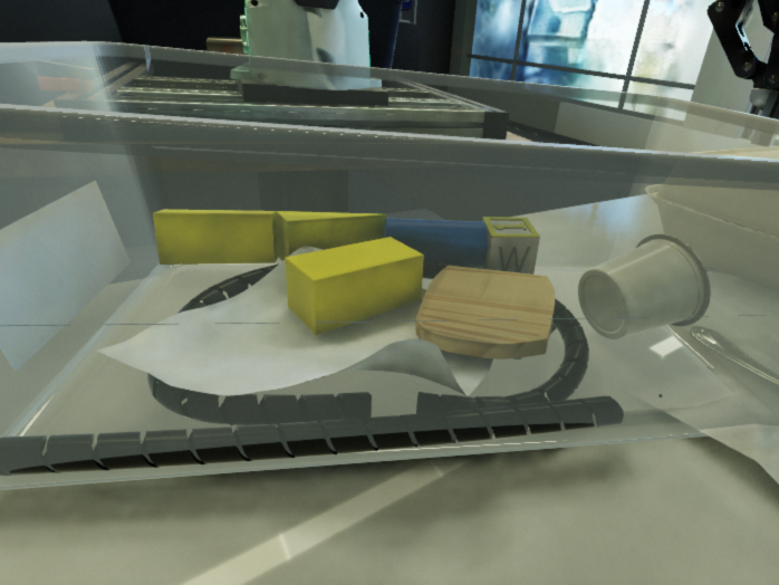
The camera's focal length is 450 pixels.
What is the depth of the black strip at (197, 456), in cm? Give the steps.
Real span: about 11.5 cm
Endpoints: (53, 468), (450, 436)
Span in the image = sqrt((450 - 53)^2 + (468 - 436)^2) = 398 px
Depth = focal length * real span / span in the image = 450 * 11.5 / 398 = 13.0 cm
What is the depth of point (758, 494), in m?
0.161
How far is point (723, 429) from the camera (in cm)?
17.5
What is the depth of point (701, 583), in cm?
13.1
